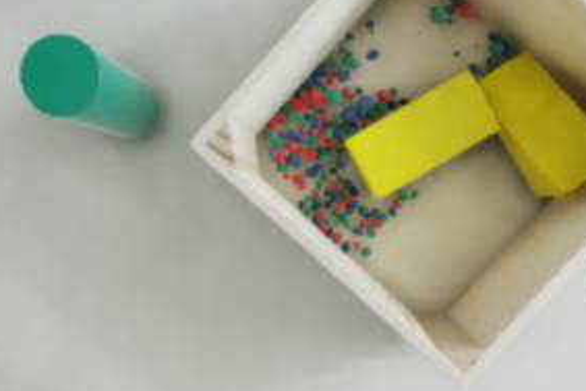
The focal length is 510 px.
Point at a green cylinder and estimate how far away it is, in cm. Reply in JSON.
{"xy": [106, 106], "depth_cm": 18.9}
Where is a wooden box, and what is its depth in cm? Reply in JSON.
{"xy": [471, 269], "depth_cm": 24.1}
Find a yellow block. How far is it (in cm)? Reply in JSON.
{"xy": [568, 160], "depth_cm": 20.8}
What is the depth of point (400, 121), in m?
0.217
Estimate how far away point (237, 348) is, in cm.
24.8
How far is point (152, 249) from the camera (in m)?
0.244
